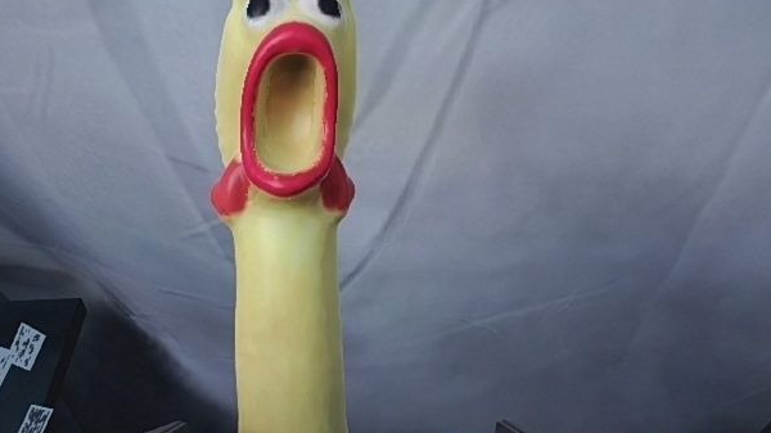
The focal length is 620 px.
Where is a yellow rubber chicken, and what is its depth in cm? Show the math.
Location: (302, 207)
Endpoints: (213, 205), (350, 203)
Apparent size = √((350 − 213)² + (205 − 203)²) = 137 px
Actual size ≈ 3.1 cm
Distance = focal length × actual size / apparent size = 620 × 3.1 / 137 = 14.0 cm
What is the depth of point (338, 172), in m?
0.139
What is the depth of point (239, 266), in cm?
13.8
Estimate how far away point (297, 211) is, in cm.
13.4
